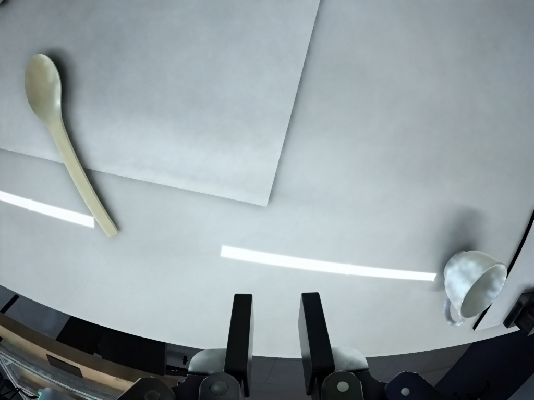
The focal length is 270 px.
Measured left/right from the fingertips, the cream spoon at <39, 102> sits 6.6 in left.
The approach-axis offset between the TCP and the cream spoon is 3.0 in.
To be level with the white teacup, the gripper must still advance 2.4 in.
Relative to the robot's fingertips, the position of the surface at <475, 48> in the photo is higher.
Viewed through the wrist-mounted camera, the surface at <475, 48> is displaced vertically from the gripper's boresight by 5.4 in up.
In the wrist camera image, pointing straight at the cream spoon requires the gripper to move up.
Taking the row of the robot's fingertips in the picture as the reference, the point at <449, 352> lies below it.
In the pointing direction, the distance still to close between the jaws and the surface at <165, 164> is 3.3 in.
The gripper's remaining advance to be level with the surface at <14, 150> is 3.0 in.
